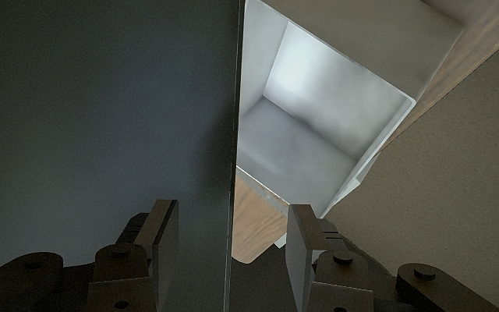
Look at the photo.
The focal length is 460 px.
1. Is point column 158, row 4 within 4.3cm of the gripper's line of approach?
No
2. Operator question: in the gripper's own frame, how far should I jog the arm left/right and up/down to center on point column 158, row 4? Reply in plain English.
Aligning the claw with point column 158, row 4 in the gripper frame takes 2cm to the left and 7cm up.
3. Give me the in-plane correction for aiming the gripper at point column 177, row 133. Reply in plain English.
The gripper is lined up with point column 177, row 133 once it moves 2cm to the left and 3cm up.
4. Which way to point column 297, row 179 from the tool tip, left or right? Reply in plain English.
In the photo, point column 297, row 179 is found to the right of the gripper.
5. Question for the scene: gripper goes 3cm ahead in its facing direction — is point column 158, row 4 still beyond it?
No
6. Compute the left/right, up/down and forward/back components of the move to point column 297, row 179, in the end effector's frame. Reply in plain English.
The hand-frame displacement from the fingertips to point column 297, row 179 is 5cm to the right, 5cm down and 22cm forward.
